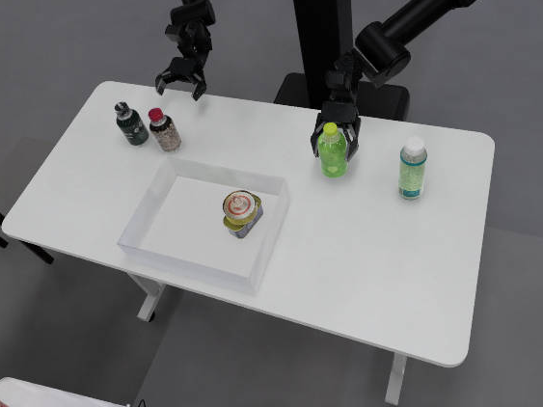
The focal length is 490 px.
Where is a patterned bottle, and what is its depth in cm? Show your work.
Location: (166, 129)
Edges: (155, 139), (176, 128)
Size in pixels = sqrt((176 - 155)^2 + (139 - 128)^2) = 24 px
Real size: about 6.5 cm
Distance from the camera = focal length * real size / size in pixels = 490 * 6.5 / 24 = 132.7 cm
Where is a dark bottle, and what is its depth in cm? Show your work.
Location: (136, 126)
Edges: (122, 133), (143, 121)
Size in pixels = sqrt((143 - 122)^2 + (133 - 121)^2) = 24 px
Real size: about 6.7 cm
Distance from the camera = focal length * real size / size in pixels = 490 * 6.7 / 24 = 136.8 cm
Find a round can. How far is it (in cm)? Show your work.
Location: (237, 206)
Edges: (222, 207), (257, 207)
Size in pixels = 257 - 222 = 35 px
Real size: about 8.2 cm
Distance from the camera = focal length * real size / size in pixels = 490 * 8.2 / 35 = 114.8 cm
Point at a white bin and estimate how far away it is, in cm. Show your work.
Location: (204, 251)
Edges: (140, 200), (276, 238)
Size in pixels = sqrt((276 - 140)^2 + (238 - 200)^2) = 141 px
Real size: about 34.8 cm
Distance from the camera = focal length * real size / size in pixels = 490 * 34.8 / 141 = 120.9 cm
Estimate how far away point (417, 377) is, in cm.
165.0
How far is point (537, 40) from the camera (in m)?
2.415
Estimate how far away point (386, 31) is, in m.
1.126
